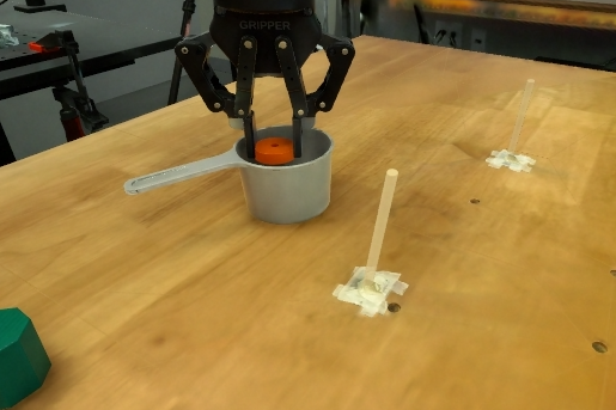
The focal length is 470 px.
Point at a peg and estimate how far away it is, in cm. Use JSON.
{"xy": [390, 184], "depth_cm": 29.3}
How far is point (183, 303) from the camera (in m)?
0.326
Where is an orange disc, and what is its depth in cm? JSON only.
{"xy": [272, 151], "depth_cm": 40.1}
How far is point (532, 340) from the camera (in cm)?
30.2
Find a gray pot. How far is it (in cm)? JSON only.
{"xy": [275, 199], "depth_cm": 39.2}
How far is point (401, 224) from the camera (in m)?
0.412
